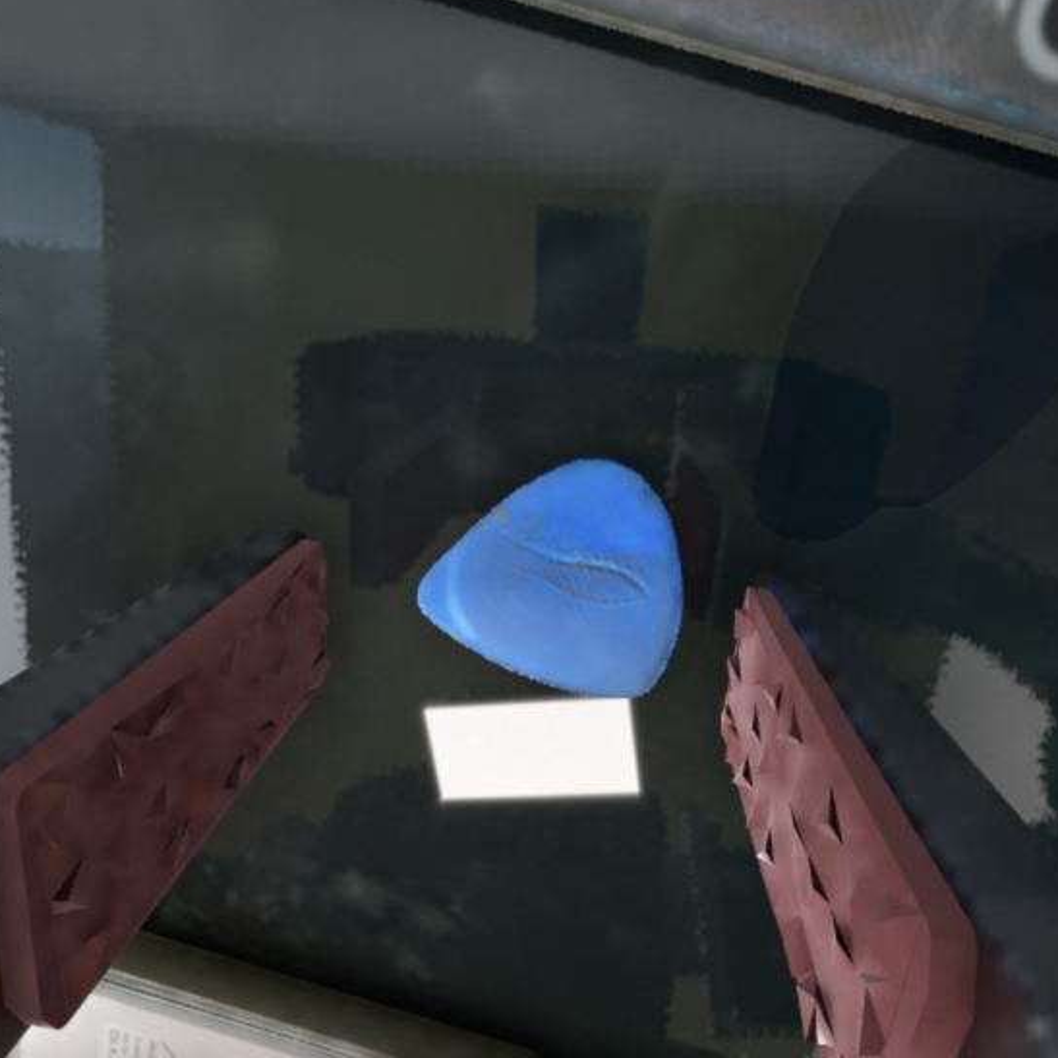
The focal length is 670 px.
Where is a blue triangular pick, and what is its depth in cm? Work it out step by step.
Location: (561, 610)
Endpoints: (512, 670), (641, 477)
Size in pixels = √((641 - 512)² + (670 - 477)²) = 232 px
Real size ≈ 3.0 cm
Depth = focal length × real size / size in pixels = 670 × 3.0 / 232 = 8.7 cm
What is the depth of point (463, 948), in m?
0.10
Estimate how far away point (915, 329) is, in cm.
7.1
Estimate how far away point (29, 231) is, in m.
0.08
